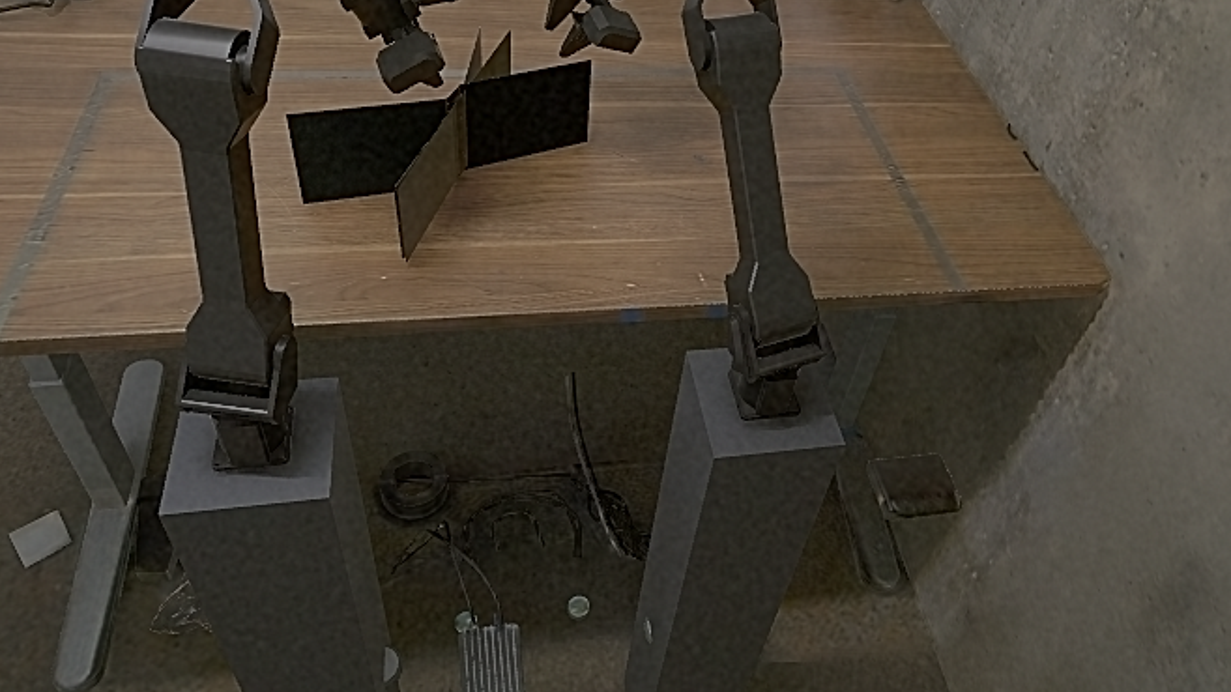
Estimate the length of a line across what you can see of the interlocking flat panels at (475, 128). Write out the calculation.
Physical size ~ 37.2 cm
Edges: (312, 203), (591, 76)
Size in the image = sqrt((591 - 312)**2 + (203 - 76)**2) = 307 px
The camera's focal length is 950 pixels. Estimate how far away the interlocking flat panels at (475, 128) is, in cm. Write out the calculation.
Distance = focal length * physical size / size in the image = 950 * 37.2 / 307 = 115.1 cm
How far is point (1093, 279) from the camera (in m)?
1.22
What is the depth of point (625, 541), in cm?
180.0
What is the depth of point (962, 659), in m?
1.64
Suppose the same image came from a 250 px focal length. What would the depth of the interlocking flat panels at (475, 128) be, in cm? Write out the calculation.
Distance = focal length * physical size / size in the image = 250 * 37.2 / 307 = 30.3 cm
